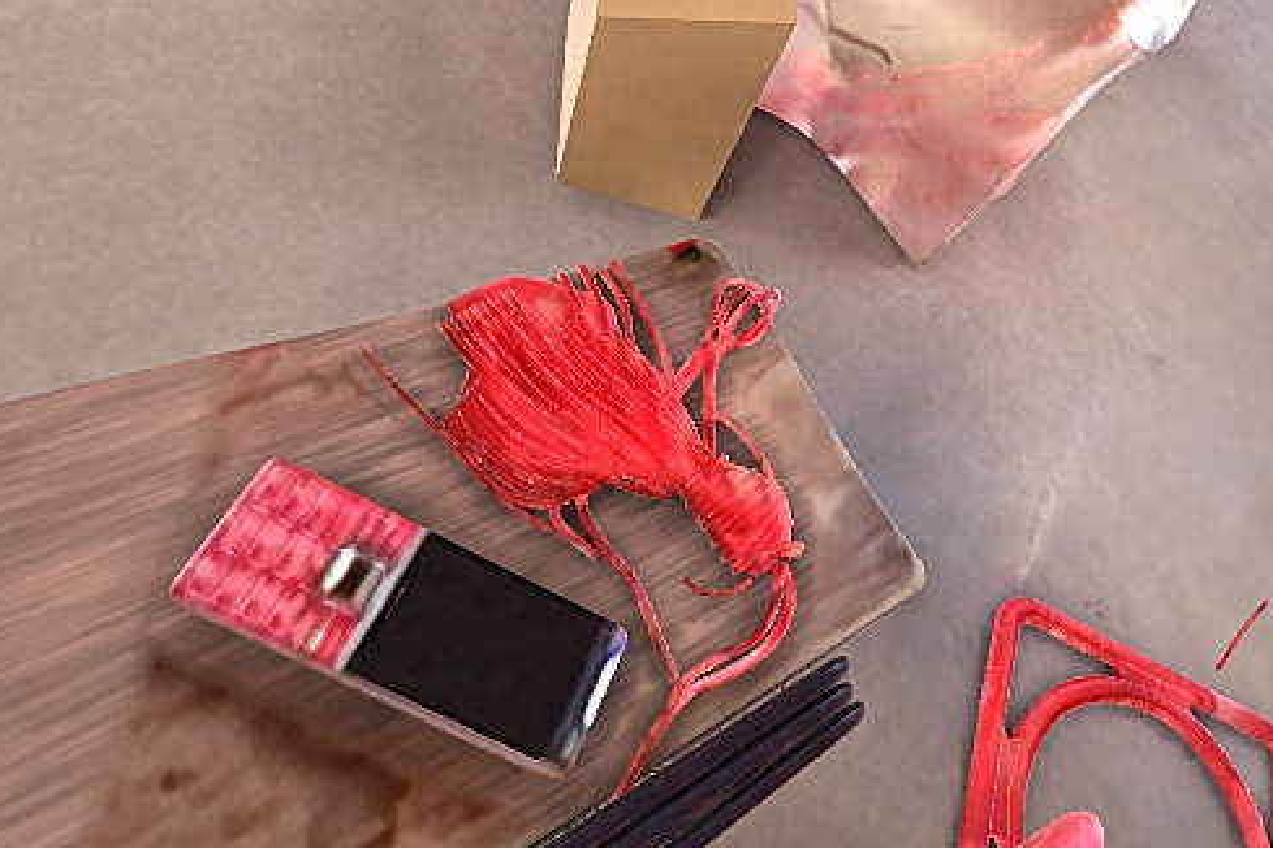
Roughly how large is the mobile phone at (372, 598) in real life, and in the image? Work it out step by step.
Physical size ≈ 12.0 cm
Opposite edges: (216, 525), (598, 705)
Size in the image = √((598 − 216)² + (705 − 525)²) = 422 px
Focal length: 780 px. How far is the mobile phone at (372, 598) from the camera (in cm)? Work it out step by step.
Distance from the camera = focal length × physical size ÷ size in the image = 780 × 12.0 ÷ 422 = 22.2 cm
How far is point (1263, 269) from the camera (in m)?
1.043
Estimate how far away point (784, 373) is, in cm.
32.7
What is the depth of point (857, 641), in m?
0.633
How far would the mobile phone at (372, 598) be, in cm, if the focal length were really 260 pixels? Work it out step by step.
Distance from the camera = focal length × physical size ÷ size in the image = 260 × 12.0 ÷ 422 = 7.4 cm
